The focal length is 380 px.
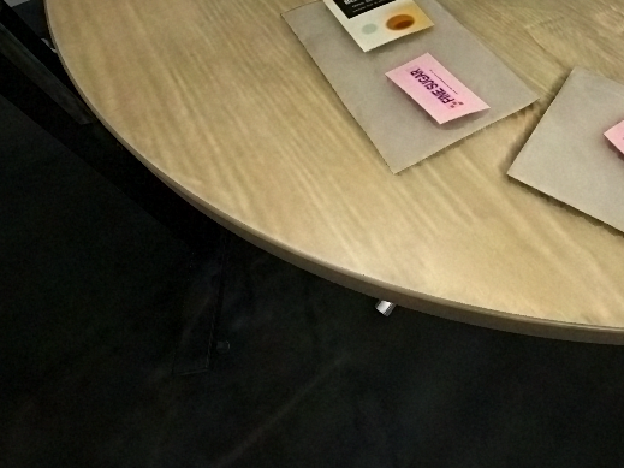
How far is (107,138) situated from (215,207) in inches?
20.92

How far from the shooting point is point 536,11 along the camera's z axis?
0.769 ft

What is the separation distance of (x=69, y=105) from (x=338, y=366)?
0.653 meters

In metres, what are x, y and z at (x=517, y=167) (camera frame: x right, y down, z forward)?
(0.113, -0.036, 0.179)

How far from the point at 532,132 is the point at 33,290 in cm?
122.9

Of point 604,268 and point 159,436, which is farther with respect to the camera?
point 159,436

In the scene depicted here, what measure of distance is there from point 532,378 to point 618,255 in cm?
73.6

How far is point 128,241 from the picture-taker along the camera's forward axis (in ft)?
3.802

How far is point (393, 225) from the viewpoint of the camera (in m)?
0.188

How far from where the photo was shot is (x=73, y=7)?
1.096ft

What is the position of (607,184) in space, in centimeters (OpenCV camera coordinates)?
(15.7, -2.6, 16.1)

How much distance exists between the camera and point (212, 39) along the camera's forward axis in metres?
0.287

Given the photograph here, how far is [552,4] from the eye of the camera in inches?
9.23

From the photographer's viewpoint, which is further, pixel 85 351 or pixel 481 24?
pixel 85 351

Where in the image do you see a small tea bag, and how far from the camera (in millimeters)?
(381,10), 255 millimeters

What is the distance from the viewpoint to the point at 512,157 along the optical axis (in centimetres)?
18.7

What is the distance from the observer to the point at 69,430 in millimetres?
970

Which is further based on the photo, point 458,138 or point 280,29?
point 280,29
